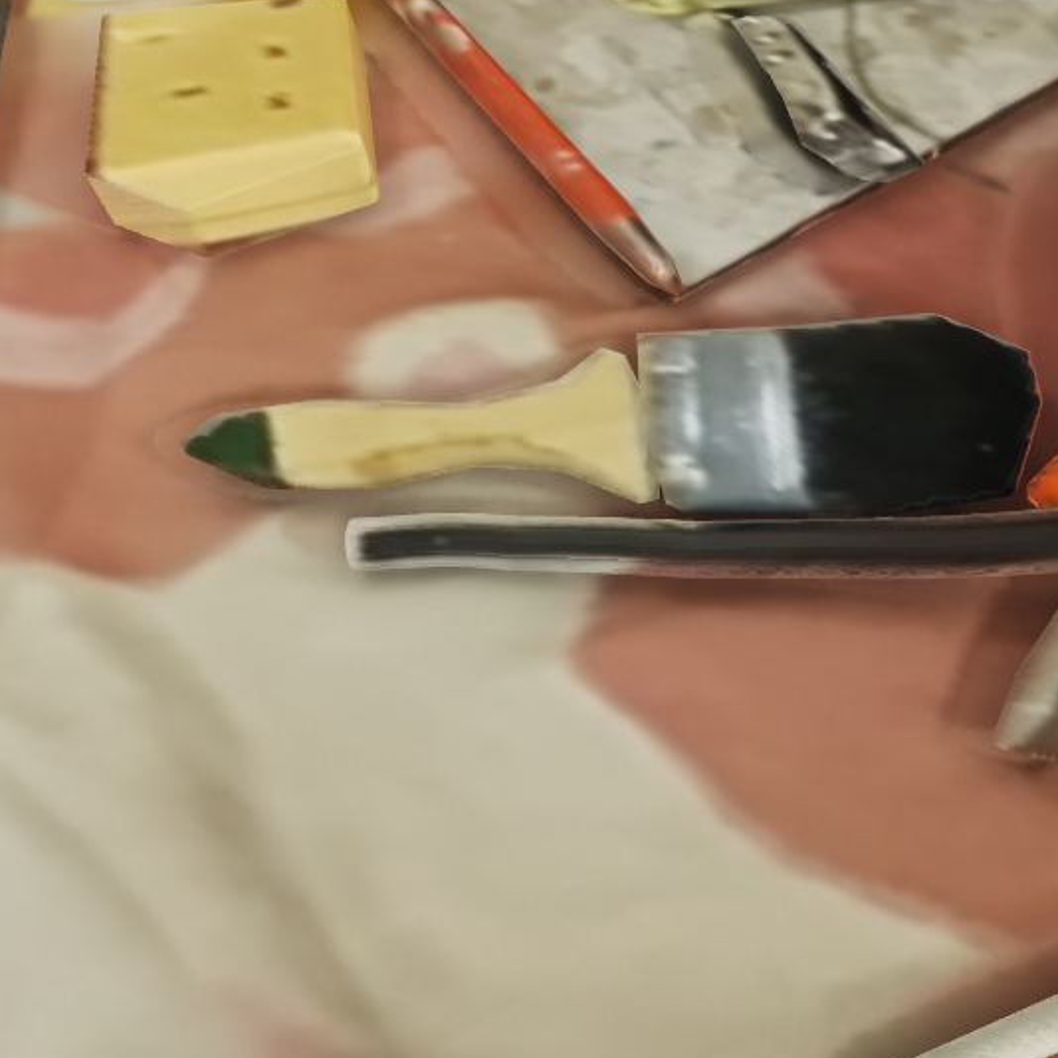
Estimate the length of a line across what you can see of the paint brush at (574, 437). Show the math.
True span ≈ 18.2 cm
Edge pixels: (208, 463), (1042, 405)
Span in pixels = √((1042 - 208)² + (463 - 405)²) = 836 px
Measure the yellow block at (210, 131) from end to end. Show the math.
True span ≈ 8.1 cm
Edge pixels: (87, 142), (370, 117)
Span in pixels = √((370 - 87)² + (142 - 117)²) = 284 px
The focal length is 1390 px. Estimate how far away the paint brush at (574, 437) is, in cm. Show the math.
Depth = focal length × true span / span in pixels = 1390 × 18.2 / 836 = 30.3 cm
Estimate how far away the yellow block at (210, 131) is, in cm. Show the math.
Depth = focal length × true span / span in pixels = 1390 × 8.1 / 284 = 39.6 cm
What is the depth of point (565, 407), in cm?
31.4
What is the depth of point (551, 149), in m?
0.348
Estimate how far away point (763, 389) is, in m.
0.299
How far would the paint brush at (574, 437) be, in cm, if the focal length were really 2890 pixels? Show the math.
Depth = focal length × true span / span in pixels = 2890 × 18.2 / 836 = 62.9 cm
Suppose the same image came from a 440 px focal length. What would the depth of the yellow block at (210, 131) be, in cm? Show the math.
Depth = focal length × true span / span in pixels = 440 × 8.1 / 284 = 12.5 cm
